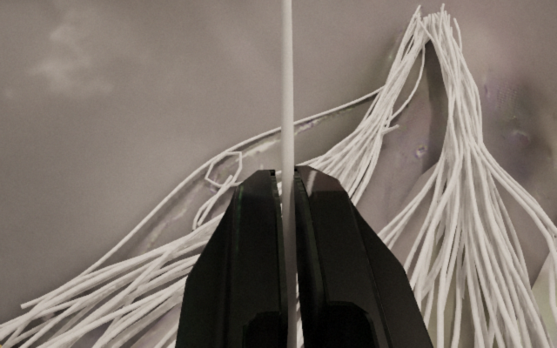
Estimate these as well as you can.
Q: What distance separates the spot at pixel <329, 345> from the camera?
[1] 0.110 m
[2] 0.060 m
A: 2
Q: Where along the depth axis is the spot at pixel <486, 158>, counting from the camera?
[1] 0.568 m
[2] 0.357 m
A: 2
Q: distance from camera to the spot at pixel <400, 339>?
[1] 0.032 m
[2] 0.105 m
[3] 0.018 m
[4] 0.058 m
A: 4
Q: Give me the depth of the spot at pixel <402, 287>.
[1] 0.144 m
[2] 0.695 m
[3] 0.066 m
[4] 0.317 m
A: 3
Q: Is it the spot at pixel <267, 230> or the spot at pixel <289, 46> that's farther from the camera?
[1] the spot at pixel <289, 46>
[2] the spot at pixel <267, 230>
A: 1
